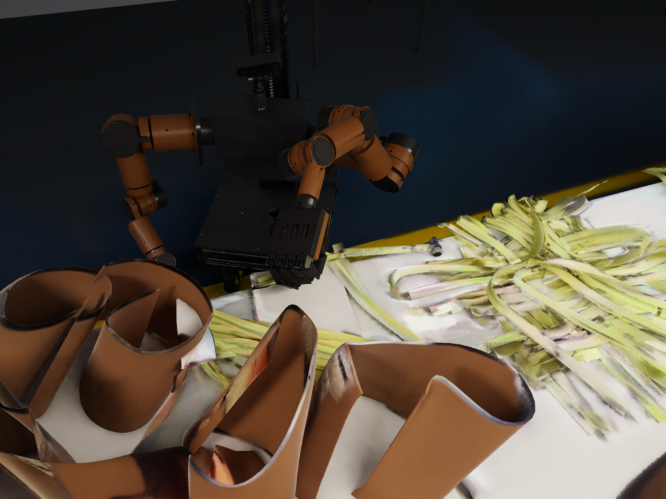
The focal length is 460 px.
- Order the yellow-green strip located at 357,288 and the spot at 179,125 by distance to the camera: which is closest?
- The yellow-green strip located at 357,288.
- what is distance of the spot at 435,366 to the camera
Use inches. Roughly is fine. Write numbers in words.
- Thirty-three inches.
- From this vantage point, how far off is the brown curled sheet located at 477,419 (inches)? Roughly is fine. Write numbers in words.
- Twenty-nine inches.
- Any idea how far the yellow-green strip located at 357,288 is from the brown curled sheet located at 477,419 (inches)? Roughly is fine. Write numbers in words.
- Twenty-two inches.
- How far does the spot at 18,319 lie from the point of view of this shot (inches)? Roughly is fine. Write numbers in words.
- Forty-two inches.
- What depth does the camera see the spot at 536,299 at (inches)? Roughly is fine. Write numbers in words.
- Forty-eight inches.
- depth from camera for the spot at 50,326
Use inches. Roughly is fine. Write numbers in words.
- Thirty-three inches.
